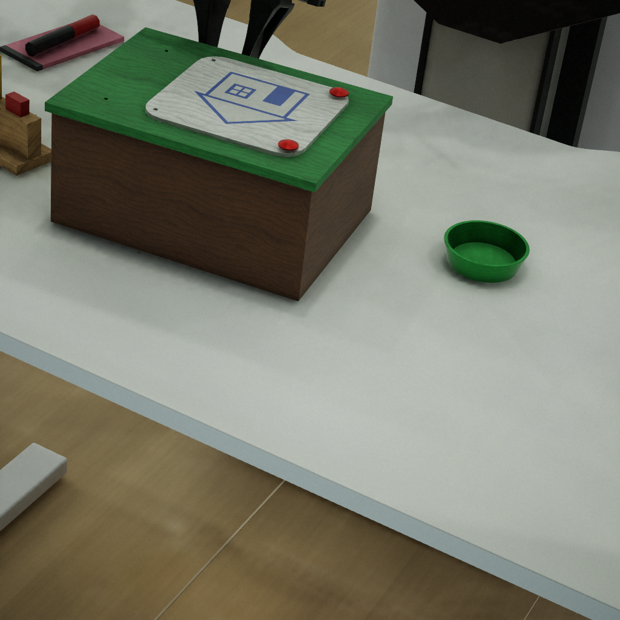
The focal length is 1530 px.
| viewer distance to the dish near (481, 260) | 128 centimetres |
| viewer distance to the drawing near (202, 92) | 124 centimetres |
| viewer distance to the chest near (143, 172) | 121 centimetres |
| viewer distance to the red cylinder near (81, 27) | 155 centimetres |
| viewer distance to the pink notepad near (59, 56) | 151 centimetres |
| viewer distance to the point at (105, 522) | 206 centimetres |
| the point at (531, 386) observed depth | 115 centimetres |
